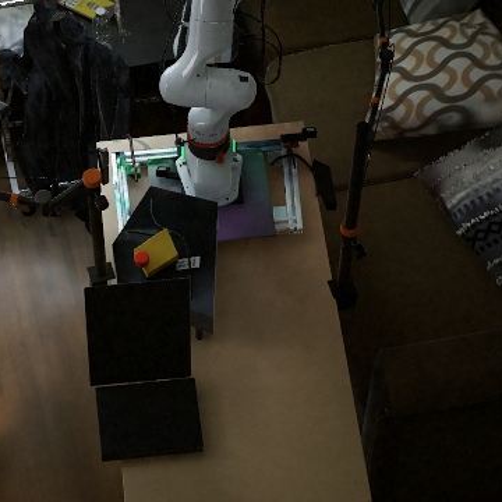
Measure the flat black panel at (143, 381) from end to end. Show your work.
True size ≈ 45.7 cm
Opposite edges: (135, 281), (150, 453)
Apparent size = √((150 - 135)² + (453 - 281)²) = 173 px
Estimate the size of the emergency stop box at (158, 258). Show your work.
True size ≈ 9.2 cm
Opposite edges: (147, 240), (166, 270)
Apparent size = √((166 - 147)² + (270 - 240)²) = 36 px
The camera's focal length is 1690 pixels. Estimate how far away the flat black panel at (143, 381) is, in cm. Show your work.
Distance = focal length × true size / apparent size = 1690 × 45.7 / 173 = 446.4 cm
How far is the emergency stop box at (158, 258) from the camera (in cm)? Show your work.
Distance = focal length × true size / apparent size = 1690 × 9.2 / 36 = 431.9 cm
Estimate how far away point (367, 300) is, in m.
4.89
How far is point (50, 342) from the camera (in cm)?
539.1
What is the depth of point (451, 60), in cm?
512.1
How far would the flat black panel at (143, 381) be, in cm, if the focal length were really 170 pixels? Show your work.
Distance = focal length × true size / apparent size = 170 × 45.7 / 173 = 44.9 cm
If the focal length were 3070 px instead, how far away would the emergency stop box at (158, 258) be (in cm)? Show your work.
Distance = focal length × true size / apparent size = 3070 × 9.2 / 36 = 784.6 cm
